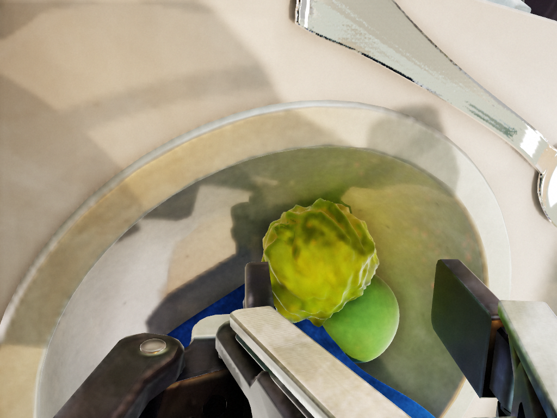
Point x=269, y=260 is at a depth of 202 mm.
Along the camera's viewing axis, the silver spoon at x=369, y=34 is 145 mm out.
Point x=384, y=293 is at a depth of 217 mm.
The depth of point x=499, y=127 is 166 mm.
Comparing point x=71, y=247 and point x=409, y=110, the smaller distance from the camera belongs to point x=71, y=247.
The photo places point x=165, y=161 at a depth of 138 mm.
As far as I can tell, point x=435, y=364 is 224 mm from the camera.
